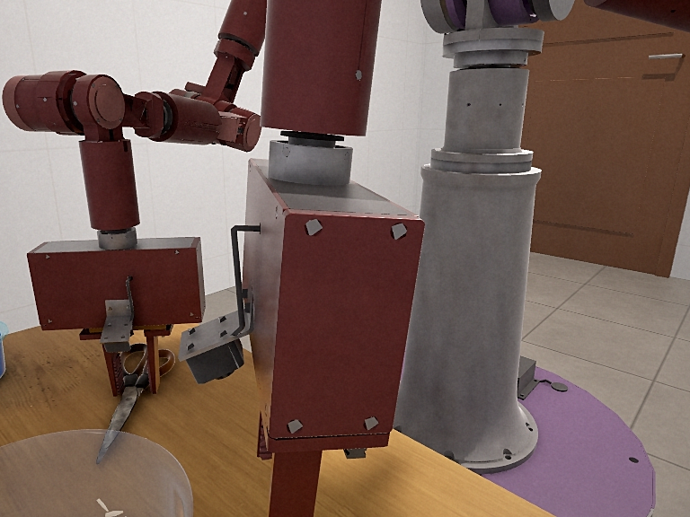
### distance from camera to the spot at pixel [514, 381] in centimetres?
74.0

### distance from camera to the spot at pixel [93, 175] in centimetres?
43.7

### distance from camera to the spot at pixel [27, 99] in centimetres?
42.9

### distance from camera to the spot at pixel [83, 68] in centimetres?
155.1

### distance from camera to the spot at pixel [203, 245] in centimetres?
206.9

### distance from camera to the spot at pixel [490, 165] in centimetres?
63.4

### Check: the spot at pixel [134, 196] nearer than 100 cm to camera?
yes

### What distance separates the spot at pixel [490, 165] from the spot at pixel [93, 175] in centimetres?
46.5

